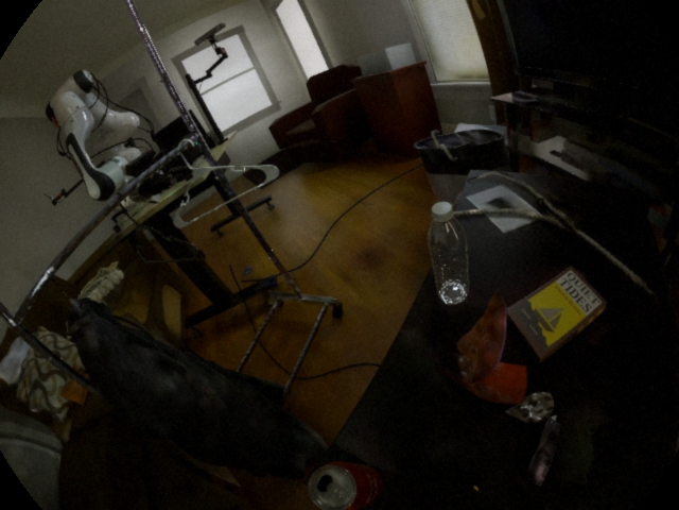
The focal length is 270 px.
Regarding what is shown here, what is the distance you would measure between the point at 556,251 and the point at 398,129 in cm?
174.0

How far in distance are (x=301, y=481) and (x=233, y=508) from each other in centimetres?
30.8

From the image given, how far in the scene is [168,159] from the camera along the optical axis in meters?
0.59

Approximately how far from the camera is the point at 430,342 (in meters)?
0.42

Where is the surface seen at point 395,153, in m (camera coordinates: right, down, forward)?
(0.468, -0.852, 2.128)

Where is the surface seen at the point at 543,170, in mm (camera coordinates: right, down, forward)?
(1232, -509, 1246)

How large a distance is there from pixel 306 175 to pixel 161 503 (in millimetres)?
2609

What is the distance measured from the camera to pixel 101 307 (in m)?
0.49

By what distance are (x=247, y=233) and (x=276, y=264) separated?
1232mm

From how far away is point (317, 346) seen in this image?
1.04 metres

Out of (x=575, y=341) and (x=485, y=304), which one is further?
(x=485, y=304)

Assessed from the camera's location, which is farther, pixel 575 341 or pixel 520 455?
pixel 575 341

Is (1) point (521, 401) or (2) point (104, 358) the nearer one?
(1) point (521, 401)

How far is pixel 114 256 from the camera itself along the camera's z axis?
1429 millimetres

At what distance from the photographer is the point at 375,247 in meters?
1.36

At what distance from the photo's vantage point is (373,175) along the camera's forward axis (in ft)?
6.49

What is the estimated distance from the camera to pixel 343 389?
86.8 centimetres

